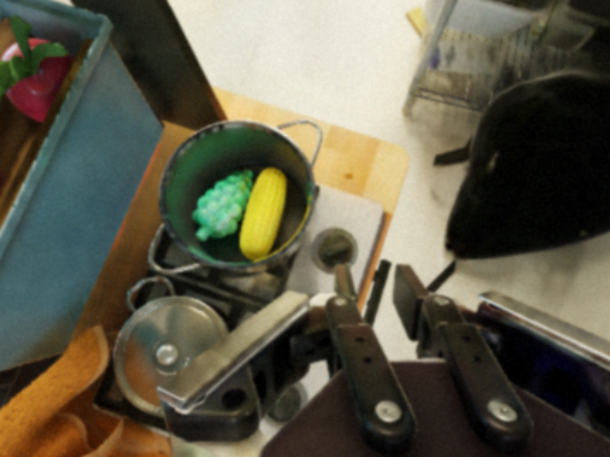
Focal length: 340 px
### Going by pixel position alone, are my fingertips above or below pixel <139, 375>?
The fingertips appear above pixel <139, 375> in the 2D image.

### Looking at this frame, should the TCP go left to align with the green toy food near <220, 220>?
yes

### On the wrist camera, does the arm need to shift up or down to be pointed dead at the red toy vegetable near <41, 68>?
I'd say up.

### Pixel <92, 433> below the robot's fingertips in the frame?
Yes.

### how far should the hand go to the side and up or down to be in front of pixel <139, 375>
Move the gripper 17.6 cm left and 12.2 cm down.

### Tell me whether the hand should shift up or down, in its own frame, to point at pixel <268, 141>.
In the gripper's frame, pointing straight at pixel <268, 141> requires the gripper to move up.

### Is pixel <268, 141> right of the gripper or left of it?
Confirmed: left.

